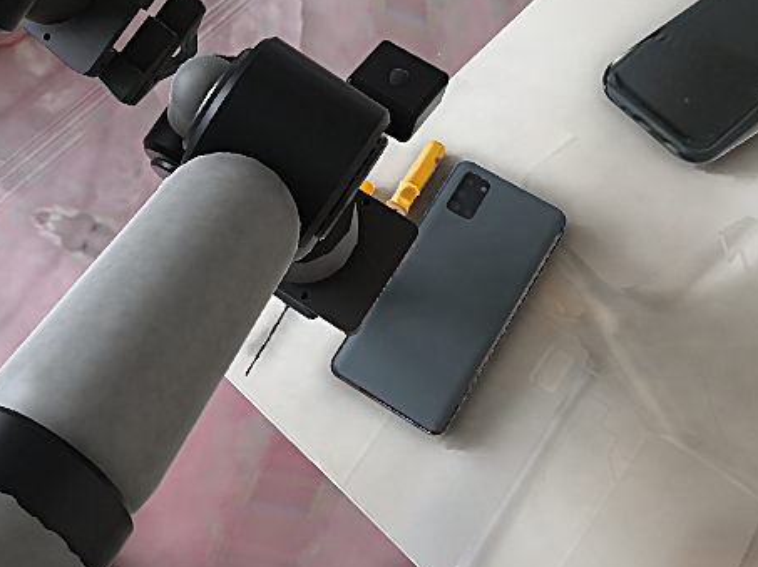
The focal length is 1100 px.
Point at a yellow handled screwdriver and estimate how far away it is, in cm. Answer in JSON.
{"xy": [420, 166], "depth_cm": 68.6}
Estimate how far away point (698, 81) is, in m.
0.69
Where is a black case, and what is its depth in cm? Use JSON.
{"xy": [703, 82], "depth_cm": 68.9}
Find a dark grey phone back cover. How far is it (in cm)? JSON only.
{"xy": [440, 315], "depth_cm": 64.3}
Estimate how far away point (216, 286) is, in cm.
35.0
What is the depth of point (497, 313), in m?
0.64
